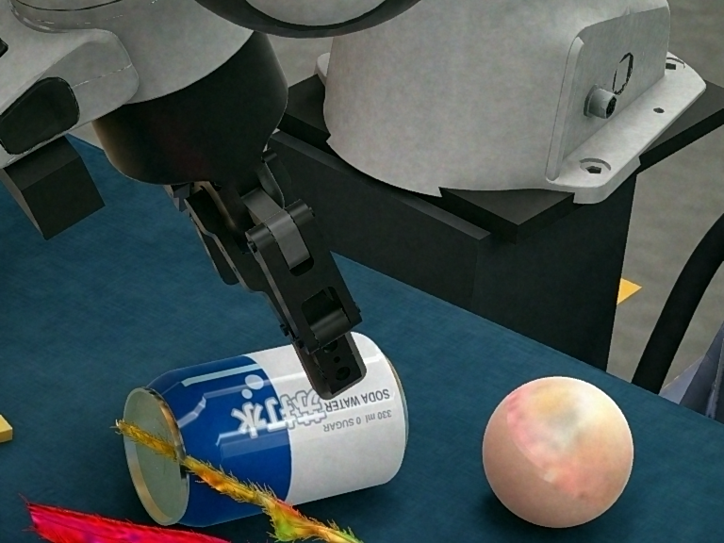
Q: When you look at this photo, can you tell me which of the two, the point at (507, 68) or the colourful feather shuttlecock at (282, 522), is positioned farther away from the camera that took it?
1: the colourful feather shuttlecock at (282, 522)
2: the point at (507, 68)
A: 2
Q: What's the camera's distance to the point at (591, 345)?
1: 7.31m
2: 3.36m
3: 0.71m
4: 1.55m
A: 4
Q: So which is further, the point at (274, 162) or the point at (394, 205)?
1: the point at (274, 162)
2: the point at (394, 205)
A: 2
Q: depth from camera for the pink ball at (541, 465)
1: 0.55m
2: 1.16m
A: 2
